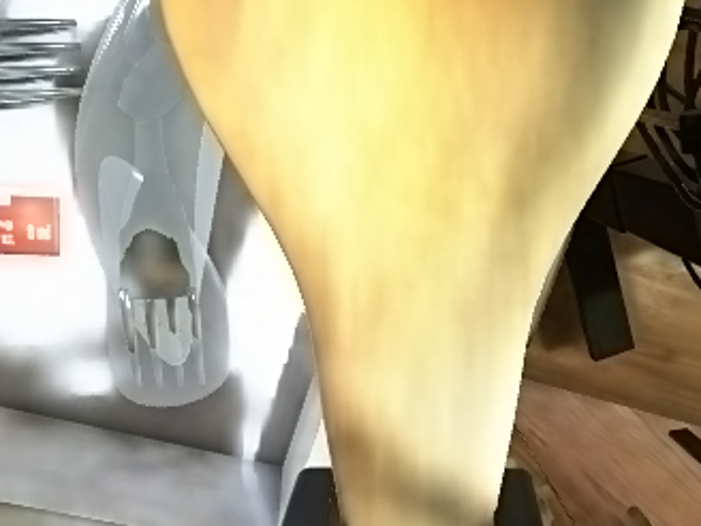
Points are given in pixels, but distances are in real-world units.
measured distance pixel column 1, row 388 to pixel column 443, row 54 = 24.2 cm
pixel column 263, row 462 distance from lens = 28.4 cm
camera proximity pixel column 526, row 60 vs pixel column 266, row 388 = Pixel column 526, row 60
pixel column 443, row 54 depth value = 8.9 cm
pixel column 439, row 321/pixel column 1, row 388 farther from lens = Pixel column 1, row 388
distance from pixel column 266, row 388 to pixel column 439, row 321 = 20.0 cm
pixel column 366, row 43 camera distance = 8.9 cm
